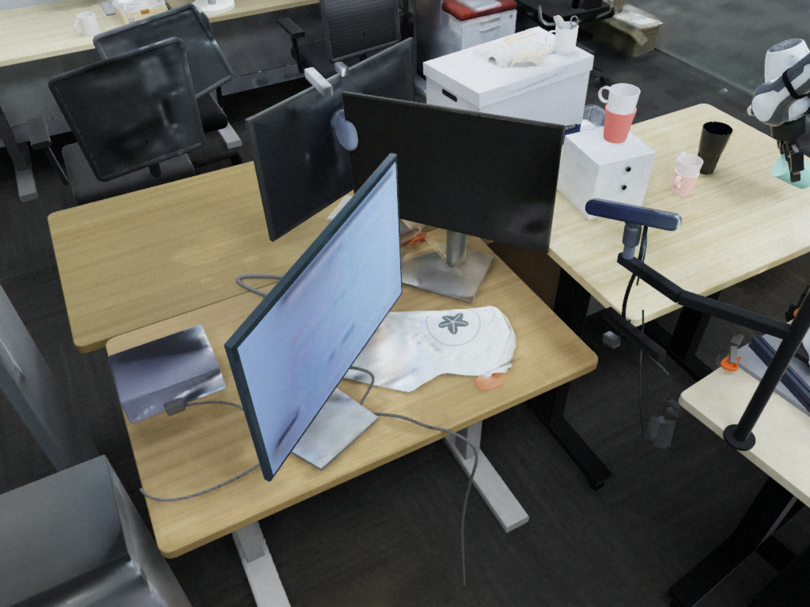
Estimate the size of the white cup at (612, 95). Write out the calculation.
Physical size ≈ 10.4 cm
Edge pixels: (598, 92), (637, 102)
Apparent size = √((637 - 598)² + (102 - 92)²) = 40 px
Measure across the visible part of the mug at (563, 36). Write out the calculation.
Physical size ≈ 9.9 cm
Edge pixels: (546, 34), (576, 39)
Apparent size = √((576 - 546)² + (39 - 34)²) = 30 px
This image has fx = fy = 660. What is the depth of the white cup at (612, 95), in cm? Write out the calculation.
Depth = focal length × physical size / apparent size = 660 × 10.4 / 40 = 171.6 cm
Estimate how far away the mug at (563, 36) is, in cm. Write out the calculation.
Depth = focal length × physical size / apparent size = 660 × 9.9 / 30 = 217.8 cm
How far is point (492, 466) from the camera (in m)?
2.180
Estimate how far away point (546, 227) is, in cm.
156.3
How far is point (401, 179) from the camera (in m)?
1.642
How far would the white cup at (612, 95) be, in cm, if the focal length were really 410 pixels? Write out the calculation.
Depth = focal length × physical size / apparent size = 410 × 10.4 / 40 = 106.6 cm
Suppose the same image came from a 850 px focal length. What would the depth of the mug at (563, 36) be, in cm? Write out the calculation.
Depth = focal length × physical size / apparent size = 850 × 9.9 / 30 = 280.5 cm
